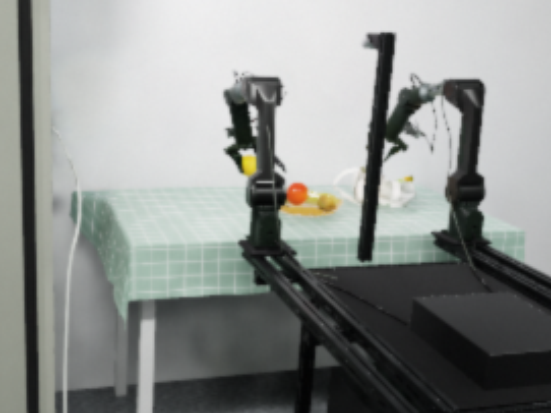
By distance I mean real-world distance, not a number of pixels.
Operator: Distance from point [110, 293] to point [147, 129]?
Robot: Close to 0.60 metres.
Operator: Depth to point [385, 204], please.
Robot: Roughly 2.42 metres from the viewpoint.
Operator: Out of point [535, 324] and point [352, 102], which is closer in?
Robot: Pretty sure it's point [535, 324].
Operator: Tell me the distance from the camera to point [159, 178].
Robot: It's 2.48 metres away.
Operator: Work out how far point [147, 129] is from the camera's viewpoint.
Robot: The camera is 2.42 metres from point [147, 129].
Operator: Find the depth of point [110, 293].
Robot: Somewhere near 2.53 metres.
